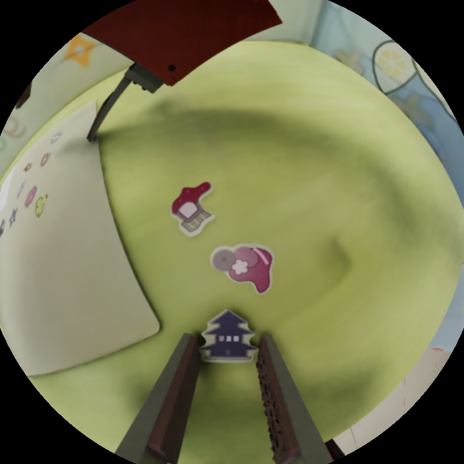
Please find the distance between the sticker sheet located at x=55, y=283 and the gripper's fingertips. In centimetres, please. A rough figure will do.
13 cm
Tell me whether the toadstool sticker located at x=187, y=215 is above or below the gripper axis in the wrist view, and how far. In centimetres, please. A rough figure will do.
up by 7 cm
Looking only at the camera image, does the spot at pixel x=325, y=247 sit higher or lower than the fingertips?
higher
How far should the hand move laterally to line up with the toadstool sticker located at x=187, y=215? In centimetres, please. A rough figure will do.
left by 2 cm
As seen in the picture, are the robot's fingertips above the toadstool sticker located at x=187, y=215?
no
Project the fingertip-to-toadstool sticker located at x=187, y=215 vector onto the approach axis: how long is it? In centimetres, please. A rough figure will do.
3 cm
